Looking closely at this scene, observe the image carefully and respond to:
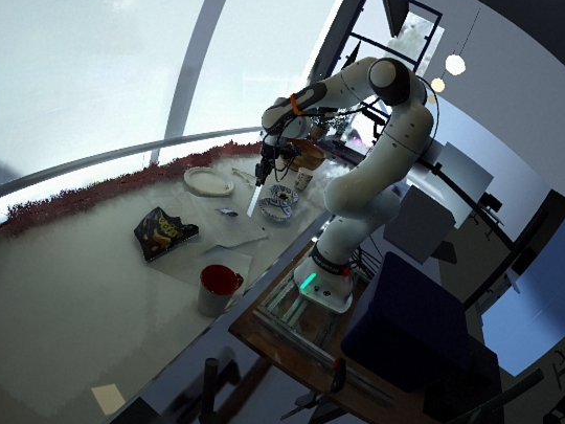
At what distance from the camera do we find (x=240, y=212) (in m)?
1.007

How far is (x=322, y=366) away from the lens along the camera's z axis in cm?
64.2

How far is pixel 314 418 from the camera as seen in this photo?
3.641ft

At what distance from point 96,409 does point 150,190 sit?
75.8 cm

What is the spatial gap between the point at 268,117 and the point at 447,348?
2.848 feet

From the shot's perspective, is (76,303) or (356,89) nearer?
(76,303)

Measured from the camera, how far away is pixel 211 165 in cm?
123.2

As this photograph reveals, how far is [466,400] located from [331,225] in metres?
0.771

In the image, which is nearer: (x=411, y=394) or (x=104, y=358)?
(x=104, y=358)

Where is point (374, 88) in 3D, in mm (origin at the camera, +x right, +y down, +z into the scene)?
(215, -290, 553)

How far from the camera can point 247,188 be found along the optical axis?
1.180 metres

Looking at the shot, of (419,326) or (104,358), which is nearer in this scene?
(104,358)

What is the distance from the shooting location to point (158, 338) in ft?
1.606

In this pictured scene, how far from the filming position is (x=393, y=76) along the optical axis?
504 mm

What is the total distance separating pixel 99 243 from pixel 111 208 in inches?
6.42

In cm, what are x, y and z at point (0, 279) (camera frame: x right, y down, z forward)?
(-68.7, 15.3, 36.6)

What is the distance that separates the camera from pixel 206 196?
39.71 inches
